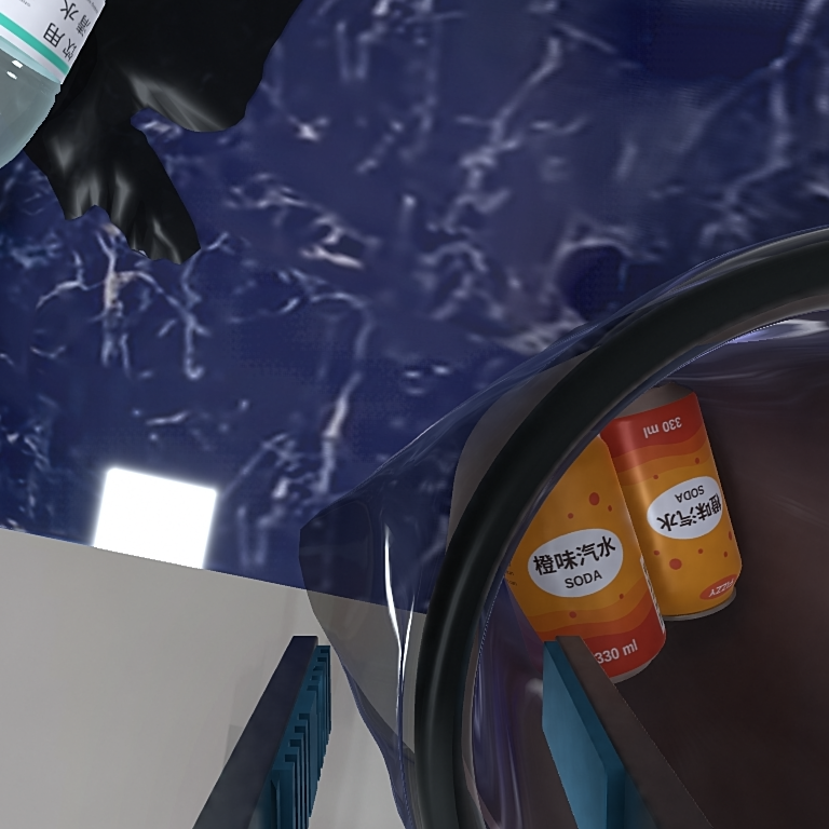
Euclidean distance to the point at (696, 549) from fingertips: 20.1 cm
required lateral move for the point at (623, 471): right
required lateral move for the point at (533, 613): right
the point at (533, 613) distance along gripper axis: 13.2 cm
